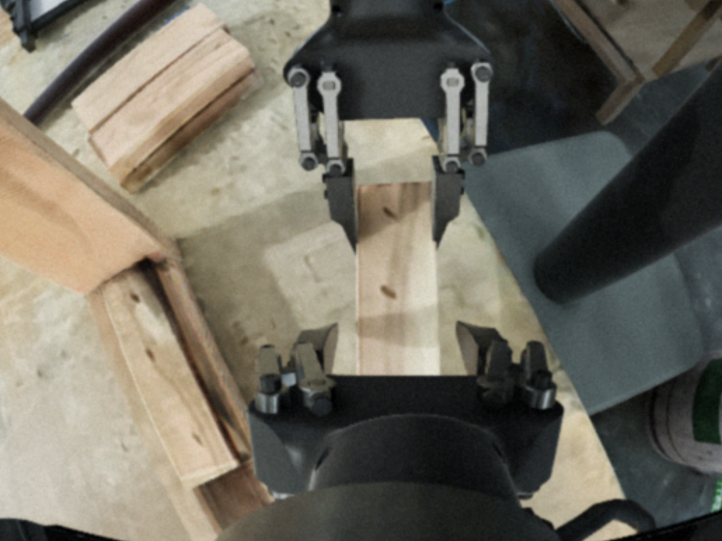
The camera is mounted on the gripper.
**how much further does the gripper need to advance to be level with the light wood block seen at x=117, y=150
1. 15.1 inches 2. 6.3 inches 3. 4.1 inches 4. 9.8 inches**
3.

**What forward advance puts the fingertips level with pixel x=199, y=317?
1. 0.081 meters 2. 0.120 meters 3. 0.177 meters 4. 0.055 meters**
1.

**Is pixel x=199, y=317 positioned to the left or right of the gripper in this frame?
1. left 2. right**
1.

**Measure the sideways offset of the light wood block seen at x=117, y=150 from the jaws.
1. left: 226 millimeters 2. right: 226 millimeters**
1.

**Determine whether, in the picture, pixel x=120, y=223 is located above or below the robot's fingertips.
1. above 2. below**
1.

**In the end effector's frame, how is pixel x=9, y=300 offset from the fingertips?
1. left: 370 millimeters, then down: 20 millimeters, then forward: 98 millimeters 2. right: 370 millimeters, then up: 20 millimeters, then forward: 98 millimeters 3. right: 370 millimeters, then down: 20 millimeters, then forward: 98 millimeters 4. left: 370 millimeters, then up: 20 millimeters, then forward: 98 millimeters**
1.

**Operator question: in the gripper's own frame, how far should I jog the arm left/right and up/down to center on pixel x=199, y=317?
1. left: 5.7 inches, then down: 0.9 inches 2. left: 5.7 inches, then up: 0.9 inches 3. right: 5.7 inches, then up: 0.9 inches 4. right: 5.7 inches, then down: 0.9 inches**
1.

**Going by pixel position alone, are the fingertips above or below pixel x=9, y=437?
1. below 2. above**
2.

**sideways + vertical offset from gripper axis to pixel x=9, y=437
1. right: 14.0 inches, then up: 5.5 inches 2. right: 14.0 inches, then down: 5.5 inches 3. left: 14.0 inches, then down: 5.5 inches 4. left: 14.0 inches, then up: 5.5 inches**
3.

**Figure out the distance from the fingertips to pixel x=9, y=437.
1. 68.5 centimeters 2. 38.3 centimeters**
2.

